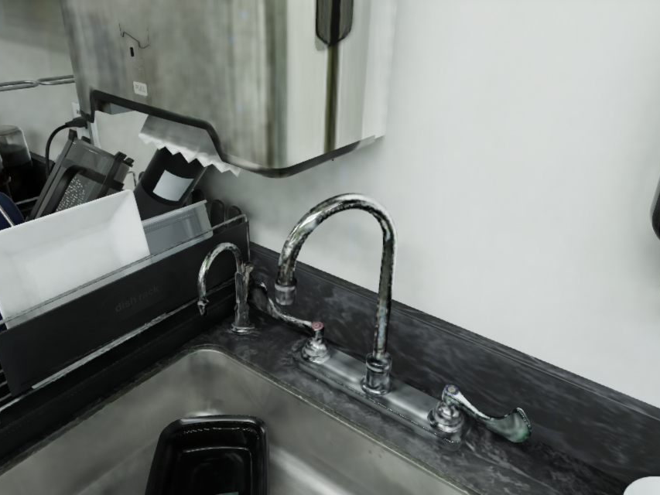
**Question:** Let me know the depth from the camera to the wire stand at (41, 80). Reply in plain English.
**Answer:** Somewhere near 71.5 centimeters.

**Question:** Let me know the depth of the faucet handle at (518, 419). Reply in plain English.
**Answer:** Somewhere near 52.5 centimeters.

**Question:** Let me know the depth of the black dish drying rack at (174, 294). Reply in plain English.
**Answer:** Somewhere near 71.1 centimeters.

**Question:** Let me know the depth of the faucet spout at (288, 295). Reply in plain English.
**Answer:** Somewhere near 51.9 centimeters.

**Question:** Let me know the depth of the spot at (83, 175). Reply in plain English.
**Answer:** Somewhere near 75.4 centimeters.

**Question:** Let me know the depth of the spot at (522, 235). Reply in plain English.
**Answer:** Somewhere near 56.2 centimeters.

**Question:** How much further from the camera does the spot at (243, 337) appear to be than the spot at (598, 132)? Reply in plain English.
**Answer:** The spot at (243, 337) is 30.6 centimeters farther back.

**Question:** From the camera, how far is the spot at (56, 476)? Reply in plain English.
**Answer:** About 65.4 centimeters.

